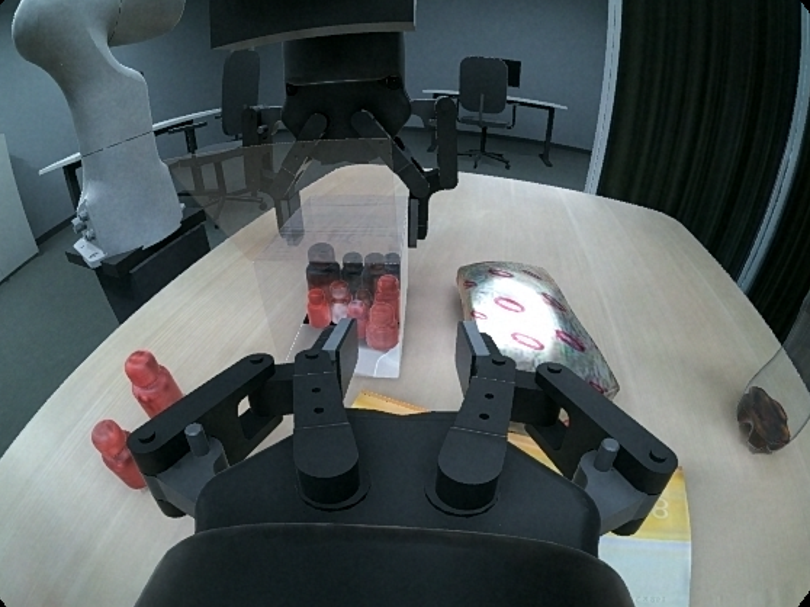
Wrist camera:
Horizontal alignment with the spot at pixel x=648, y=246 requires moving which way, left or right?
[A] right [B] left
A

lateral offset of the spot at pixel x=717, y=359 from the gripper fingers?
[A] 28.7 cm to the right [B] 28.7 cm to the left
A

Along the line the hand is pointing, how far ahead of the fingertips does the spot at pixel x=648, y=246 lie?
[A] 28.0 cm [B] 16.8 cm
A

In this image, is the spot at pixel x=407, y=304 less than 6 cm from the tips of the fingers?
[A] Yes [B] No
B

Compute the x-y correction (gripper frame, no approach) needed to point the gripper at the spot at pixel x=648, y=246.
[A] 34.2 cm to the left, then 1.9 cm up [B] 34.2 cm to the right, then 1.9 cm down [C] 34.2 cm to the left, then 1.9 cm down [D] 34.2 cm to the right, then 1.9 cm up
D

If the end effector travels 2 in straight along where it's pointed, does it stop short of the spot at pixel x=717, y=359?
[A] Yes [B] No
A

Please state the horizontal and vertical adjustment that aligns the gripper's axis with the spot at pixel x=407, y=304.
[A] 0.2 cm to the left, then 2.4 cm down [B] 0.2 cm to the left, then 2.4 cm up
A

